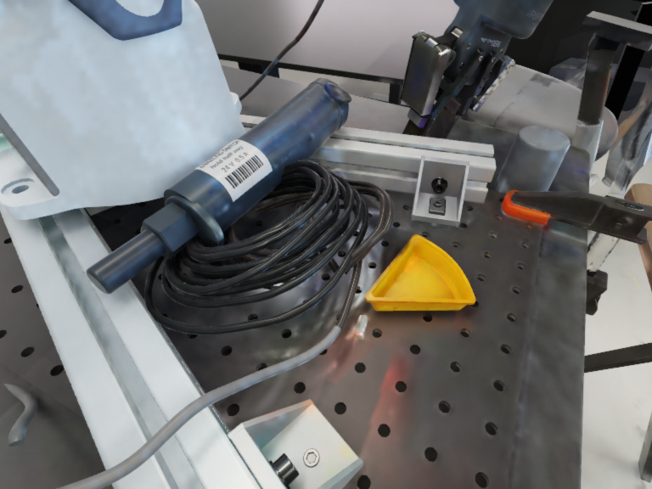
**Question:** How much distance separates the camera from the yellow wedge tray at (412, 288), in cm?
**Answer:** 23.5cm

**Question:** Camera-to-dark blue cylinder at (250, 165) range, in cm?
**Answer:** 23.4cm

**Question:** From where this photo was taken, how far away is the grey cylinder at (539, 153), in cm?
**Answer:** 27.5cm

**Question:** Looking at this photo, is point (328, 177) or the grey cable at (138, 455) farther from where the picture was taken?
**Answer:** point (328, 177)

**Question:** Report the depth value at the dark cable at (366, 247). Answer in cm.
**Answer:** 20.7cm

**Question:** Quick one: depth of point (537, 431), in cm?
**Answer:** 17.9cm

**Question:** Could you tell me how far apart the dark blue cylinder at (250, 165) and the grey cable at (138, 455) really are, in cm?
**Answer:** 16.6cm

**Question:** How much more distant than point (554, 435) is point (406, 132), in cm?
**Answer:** 17.1cm

